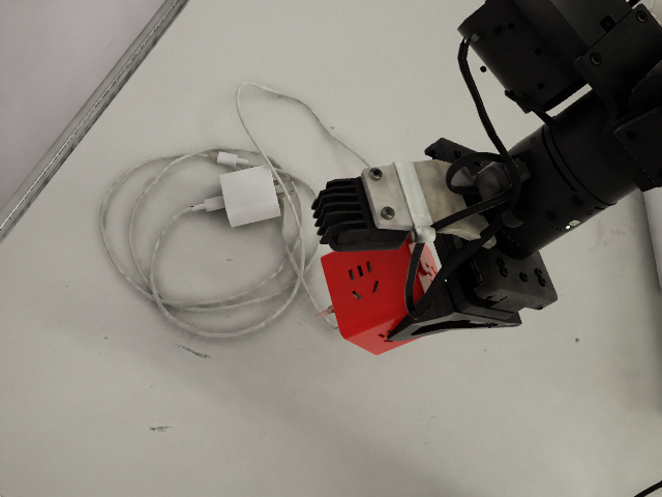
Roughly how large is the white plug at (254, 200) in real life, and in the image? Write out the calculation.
Actual span ~ 4.4 cm
Endpoints: (247, 168), (259, 220)
Span in the image = sqrt((259 - 247)**2 + (220 - 168)**2) = 53 px
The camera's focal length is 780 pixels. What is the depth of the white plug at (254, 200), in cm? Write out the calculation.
Distance = focal length * actual span / span in the image = 780 * 4.4 / 53 = 64.8 cm
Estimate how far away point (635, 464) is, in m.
0.58
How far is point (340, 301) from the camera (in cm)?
48.7
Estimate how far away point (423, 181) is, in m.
0.42
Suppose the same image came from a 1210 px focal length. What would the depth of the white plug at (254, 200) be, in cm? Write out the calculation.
Distance = focal length * actual span / span in the image = 1210 * 4.4 / 53 = 100.5 cm
